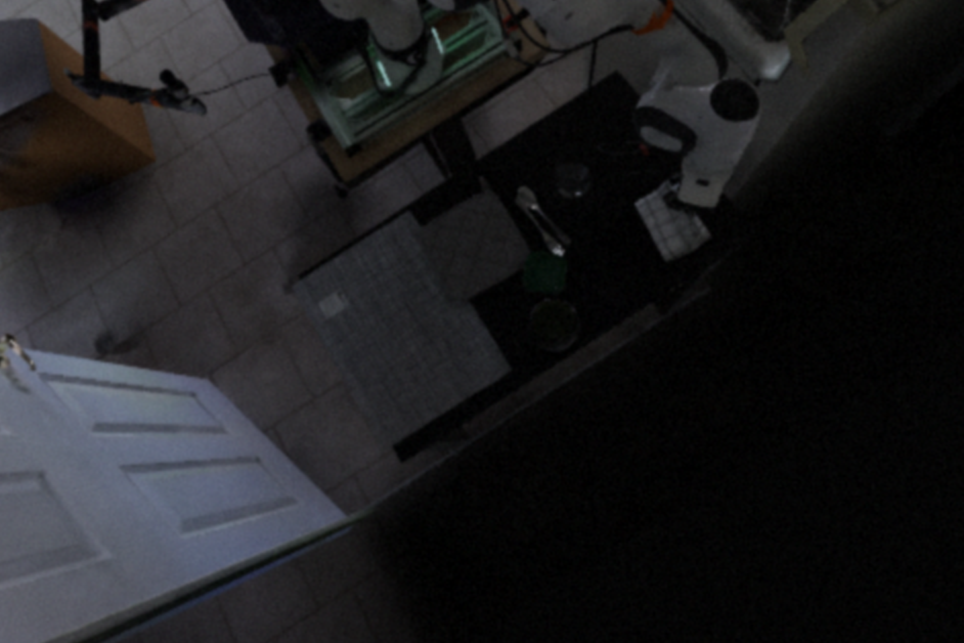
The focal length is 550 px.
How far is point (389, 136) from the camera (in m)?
1.384
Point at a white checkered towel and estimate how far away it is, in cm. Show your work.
Pixel: (682, 238)
Edge pixels: (652, 192), (690, 251)
Span in the image = sqrt((690 - 652)^2 + (251 - 192)^2) = 70 px
Actual span: about 15.0 cm
Distance from the camera = focal length * actual span / span in the image = 550 * 15.0 / 70 = 117.9 cm
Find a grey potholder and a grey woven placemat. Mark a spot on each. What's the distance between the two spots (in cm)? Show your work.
Grey potholder: at (463, 232), depth: about 126.7 cm
Grey woven placemat: at (387, 359), depth: about 123.0 cm
Gap in the image plane: about 33.2 cm
Depth gap = 126.7 - 123.0 = 3.7 cm
Total distance = sqrt(gap in the image plane^2 + depth gap^2) = sqrt(33.2^2 + 3.7^2) = 33.4 cm
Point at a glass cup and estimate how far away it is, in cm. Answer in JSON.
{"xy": [574, 170], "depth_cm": 125.3}
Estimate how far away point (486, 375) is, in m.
1.188
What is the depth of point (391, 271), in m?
1.278
